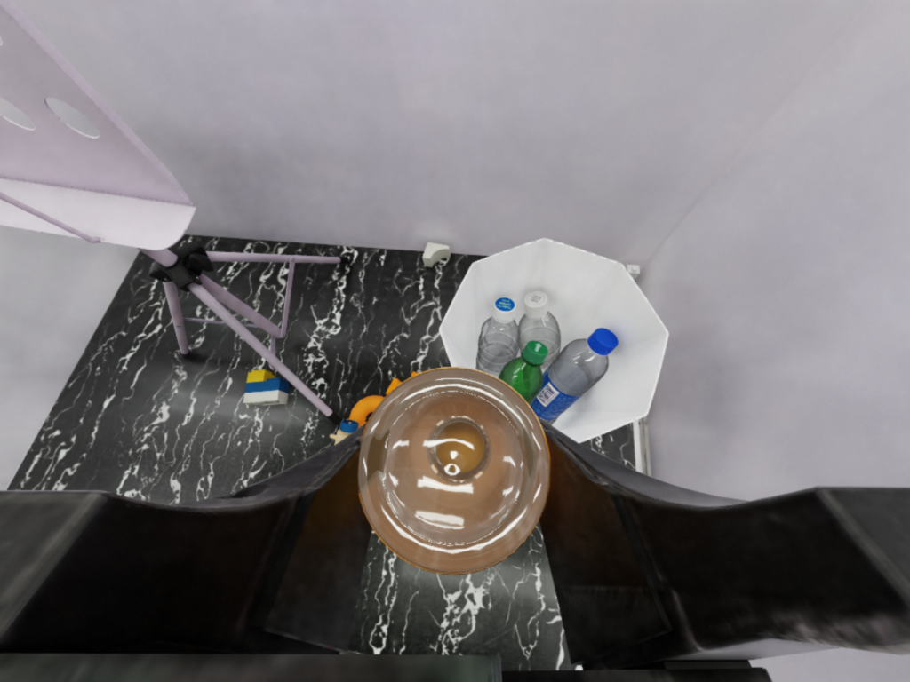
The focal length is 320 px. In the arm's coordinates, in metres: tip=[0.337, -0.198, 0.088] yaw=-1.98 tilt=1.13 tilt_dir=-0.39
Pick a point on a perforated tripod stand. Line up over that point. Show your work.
Perforated tripod stand: at (40, 179)
Where the gripper would land: (463, 429)
Offset right in the picture ≈ -0.302 m
Offset up in the picture ≈ 0.174 m
Picture right, in the arm's axes = (cos(yaw), sin(yaw)) = (cos(-1.98), sin(-1.98)) = (-0.398, -0.917)
Picture up, in the arm's axes = (-sin(yaw), cos(yaw)) = (0.917, -0.398)
Move = offset right · picture right + offset up · picture up = -0.302 · (-0.398, -0.917) + 0.174 · (0.917, -0.398) = (0.280, 0.208) m
New position = tip + move = (0.337, -0.198) + (0.280, 0.208) = (0.617, 0.010) m
Distance to move = √(0.280² + 0.208²) = 0.349 m
Lined up already (within 0.02 m)? 0.349 ≥ 0.02, so no
